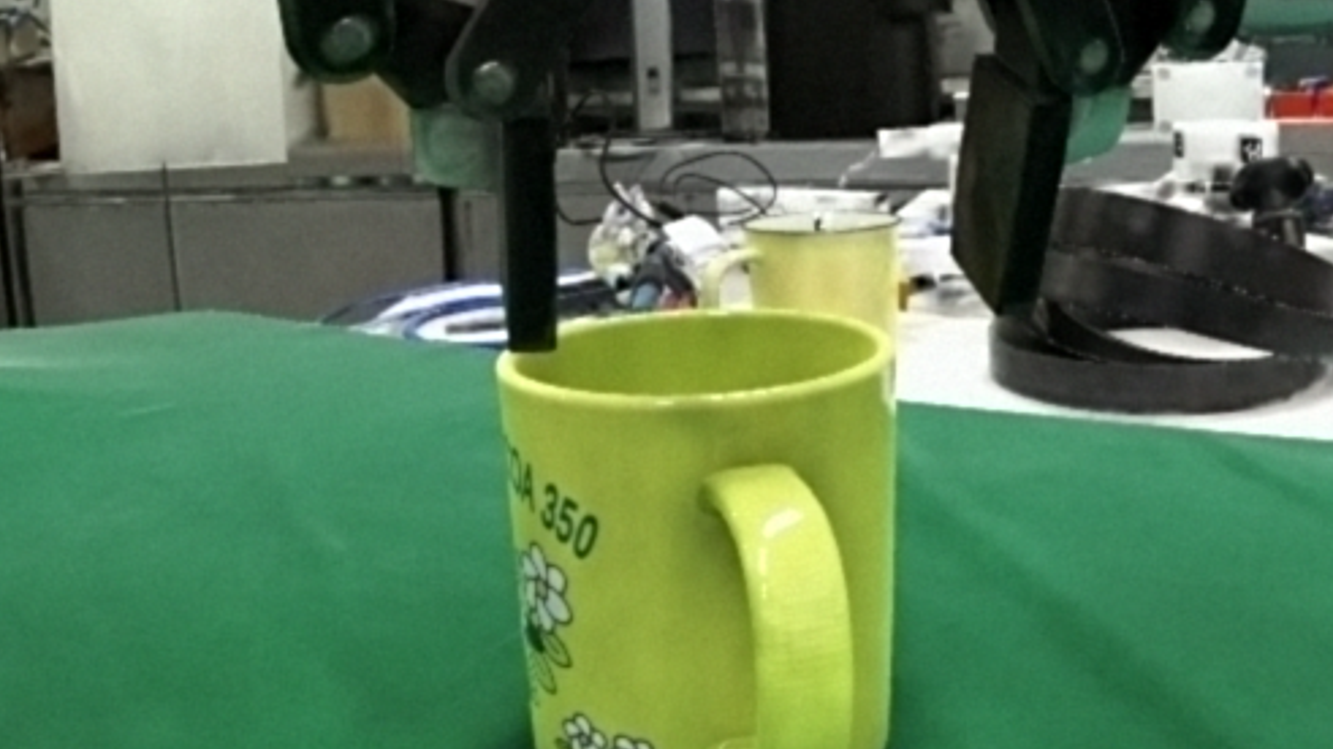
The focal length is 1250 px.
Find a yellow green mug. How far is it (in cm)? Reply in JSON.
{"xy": [688, 424], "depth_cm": 22.5}
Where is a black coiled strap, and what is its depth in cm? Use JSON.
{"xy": [1030, 370], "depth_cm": 62.1}
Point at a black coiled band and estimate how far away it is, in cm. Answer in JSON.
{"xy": [1125, 294], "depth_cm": 58.5}
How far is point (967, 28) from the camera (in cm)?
194.6
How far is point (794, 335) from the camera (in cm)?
29.7
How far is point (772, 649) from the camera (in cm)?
19.3
